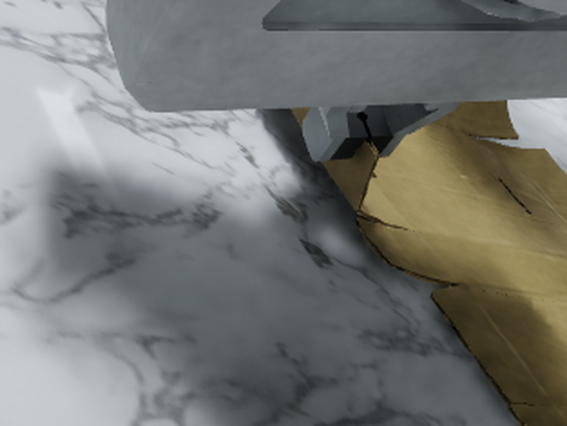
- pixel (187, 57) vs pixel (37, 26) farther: Pixel (37, 26).
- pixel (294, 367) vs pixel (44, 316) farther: Pixel (294, 367).
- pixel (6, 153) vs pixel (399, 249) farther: Pixel (399, 249).
